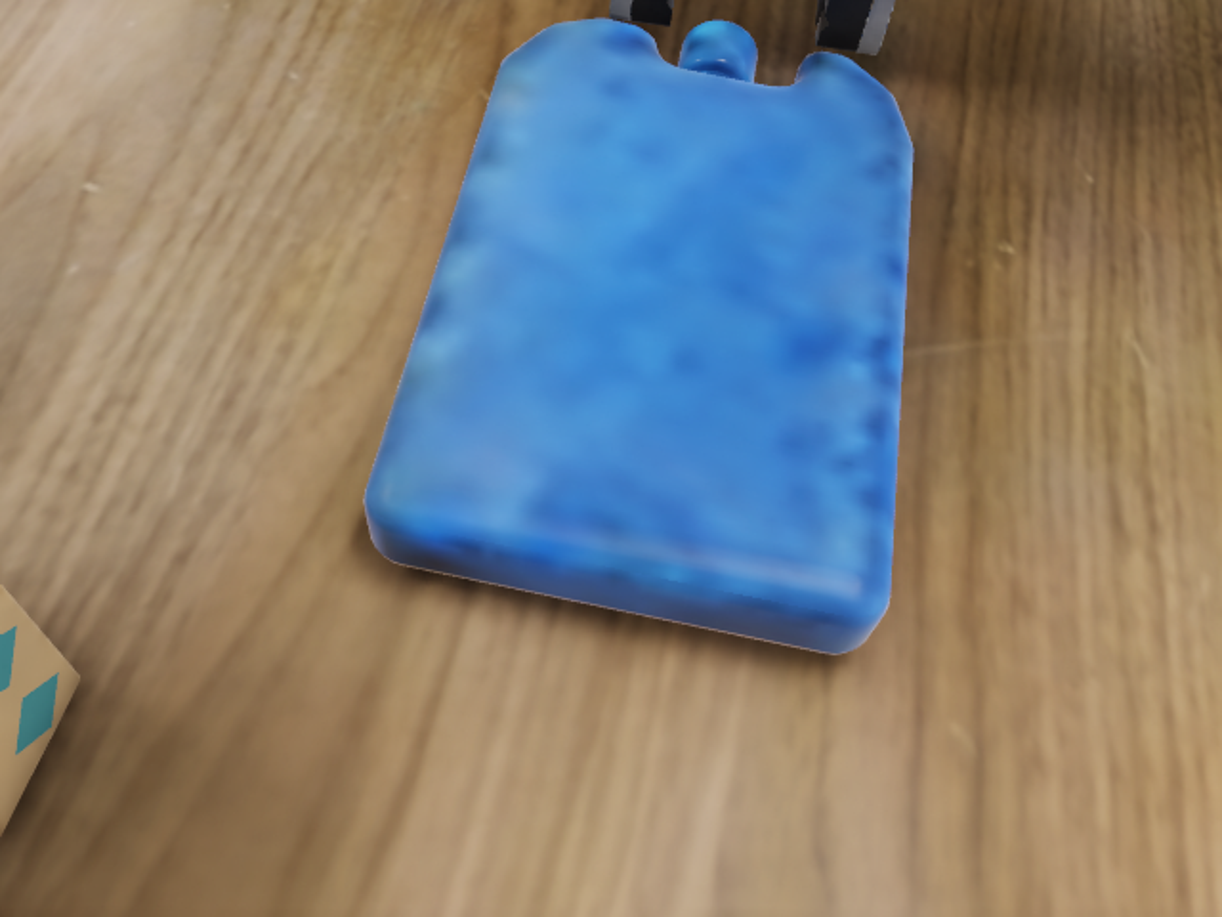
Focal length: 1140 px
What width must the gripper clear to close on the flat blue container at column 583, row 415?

8.6 centimeters

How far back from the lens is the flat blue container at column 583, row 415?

19.5 centimeters

